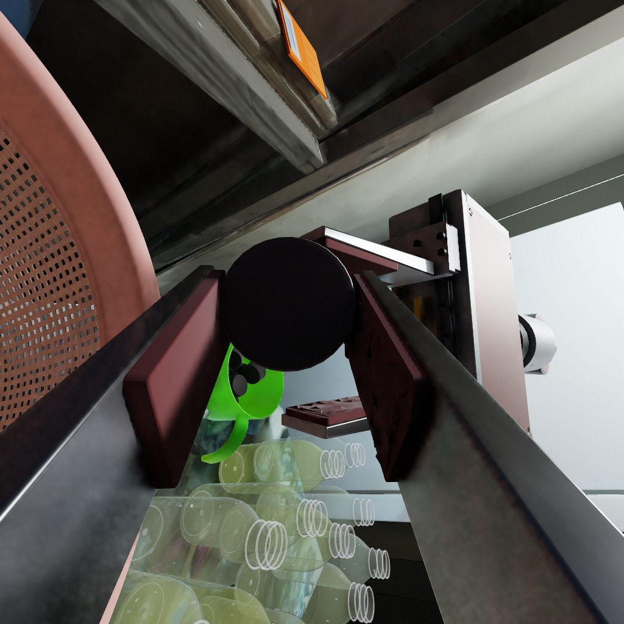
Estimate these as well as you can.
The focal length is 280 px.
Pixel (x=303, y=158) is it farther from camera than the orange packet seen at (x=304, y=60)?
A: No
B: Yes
B: Yes
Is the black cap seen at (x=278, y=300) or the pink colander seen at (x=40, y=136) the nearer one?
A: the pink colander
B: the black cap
B: the black cap
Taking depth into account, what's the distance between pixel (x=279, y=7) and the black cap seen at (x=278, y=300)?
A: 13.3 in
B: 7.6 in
A: 13.3 in
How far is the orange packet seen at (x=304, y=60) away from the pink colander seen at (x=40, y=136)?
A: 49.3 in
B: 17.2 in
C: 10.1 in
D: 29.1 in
C: 10.1 in
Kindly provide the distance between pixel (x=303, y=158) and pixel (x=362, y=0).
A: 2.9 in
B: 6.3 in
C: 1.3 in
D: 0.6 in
B: 6.3 in
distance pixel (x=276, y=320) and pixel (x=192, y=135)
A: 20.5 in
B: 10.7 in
A: 20.5 in
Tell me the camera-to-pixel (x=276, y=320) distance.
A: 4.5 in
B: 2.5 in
B: 2.5 in
